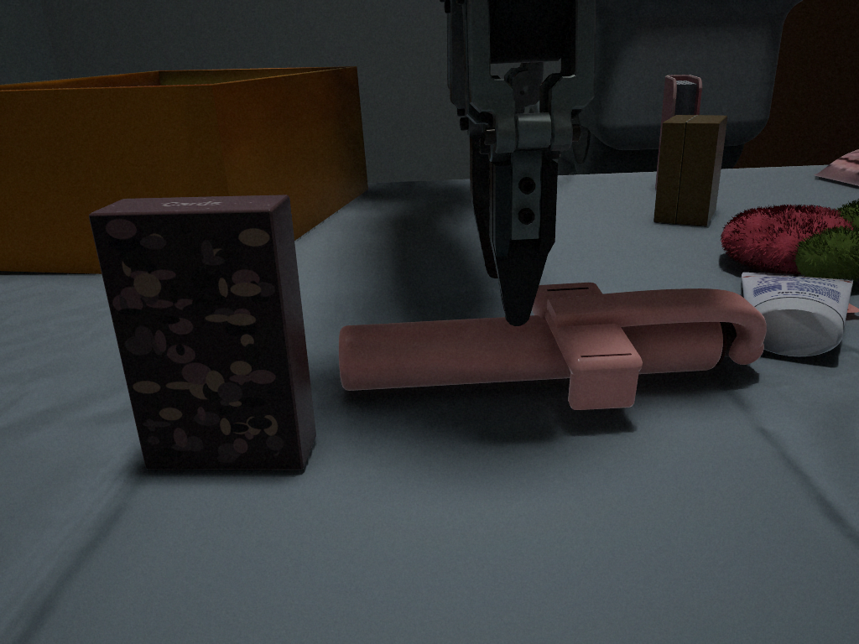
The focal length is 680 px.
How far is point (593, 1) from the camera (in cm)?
19.4
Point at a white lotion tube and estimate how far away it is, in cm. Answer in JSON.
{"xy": [788, 316], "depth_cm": 28.9}
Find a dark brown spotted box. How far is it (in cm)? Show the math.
Position in the image: (237, 302)
Edge pixels: (188, 197), (218, 469)
Apparent span = √((218 - 188)² + (469 - 197)²) = 274 px
True span ≈ 9.1 cm
Depth = focal length · true span / apparent span = 680 · 9.1 / 274 = 22.6 cm
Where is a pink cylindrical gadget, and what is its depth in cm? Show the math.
Position in the image: (651, 337)
Edge pixels: (338, 346), (764, 346)
Apparent span = 764 - 338 = 426 px
True span ≈ 17.3 cm
Depth = focal length · true span / apparent span = 680 · 17.3 / 426 = 27.6 cm
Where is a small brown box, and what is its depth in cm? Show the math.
Position in the image: (679, 196)
Edge pixels: (685, 224), (695, 114)
Apparent span = √((695 - 685)² + (224 - 114)²) = 110 px
True span ≈ 8.5 cm
Depth = focal length · true span / apparent span = 680 · 8.5 / 110 = 52.5 cm
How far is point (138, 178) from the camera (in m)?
0.417
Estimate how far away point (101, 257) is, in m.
0.203
